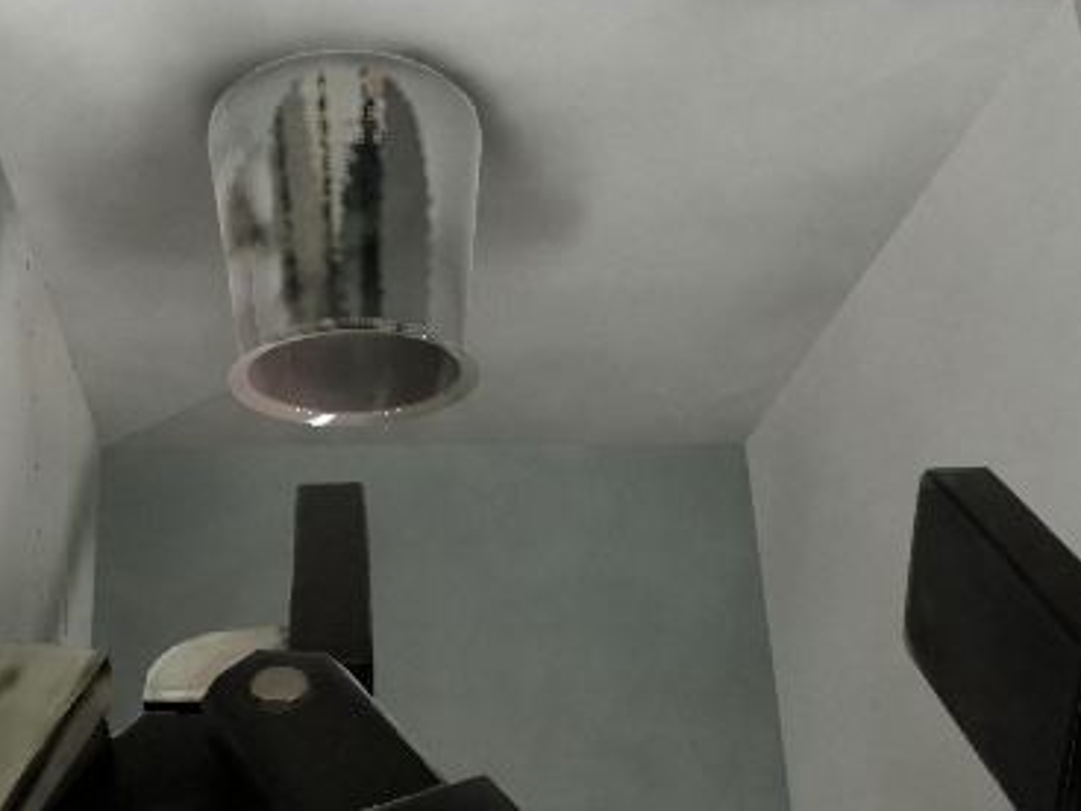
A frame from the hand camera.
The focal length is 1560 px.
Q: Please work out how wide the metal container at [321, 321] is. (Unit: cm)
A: That'd be about 5.5 centimetres.
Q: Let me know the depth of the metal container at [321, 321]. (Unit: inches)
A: 12.6 inches.
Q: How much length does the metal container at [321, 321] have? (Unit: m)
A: Roughly 0.086 metres at its longest.
